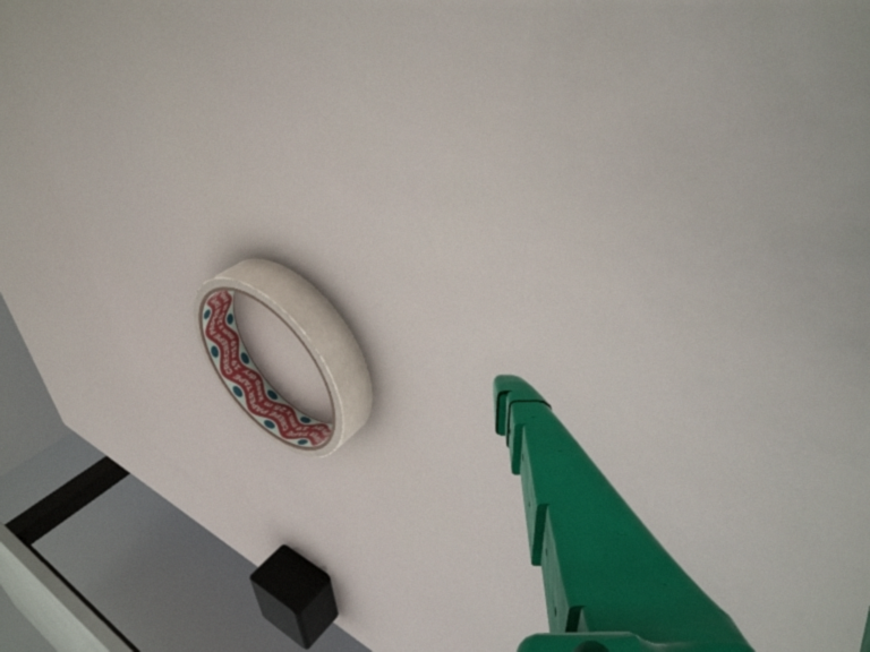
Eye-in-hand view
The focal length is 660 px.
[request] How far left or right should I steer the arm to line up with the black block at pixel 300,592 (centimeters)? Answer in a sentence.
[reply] Taken left-right from the claw, the black block at pixel 300,592 is located 7.9 cm to the left.
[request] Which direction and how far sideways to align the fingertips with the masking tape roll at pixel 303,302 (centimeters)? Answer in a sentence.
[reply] The sideways correction needed to align the end effector with the masking tape roll at pixel 303,302 is 5.1 cm to the left.
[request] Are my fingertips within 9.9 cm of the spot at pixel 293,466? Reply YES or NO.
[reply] NO
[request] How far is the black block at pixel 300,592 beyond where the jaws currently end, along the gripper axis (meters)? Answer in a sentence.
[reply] Along the gripper's pointing direction, the black block at pixel 300,592 lies ahead of the fingertips by 0.115 m.
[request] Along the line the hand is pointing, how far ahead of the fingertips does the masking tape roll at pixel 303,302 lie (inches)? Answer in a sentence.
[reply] Looking down the gripper's axis, the fingertips are behind the masking tape roll at pixel 303,302 by 4.1 in.
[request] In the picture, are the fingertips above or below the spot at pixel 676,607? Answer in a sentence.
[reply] In the picture, the fingertips are above the spot at pixel 676,607.
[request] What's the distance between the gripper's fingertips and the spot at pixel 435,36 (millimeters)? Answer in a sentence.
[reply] The Euclidean distance from the gripper fingertips to the spot at pixel 435,36 is 96 mm.
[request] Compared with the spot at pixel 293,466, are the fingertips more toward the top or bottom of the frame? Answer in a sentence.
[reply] The fingertips are closer to the top edge than the spot at pixel 293,466.
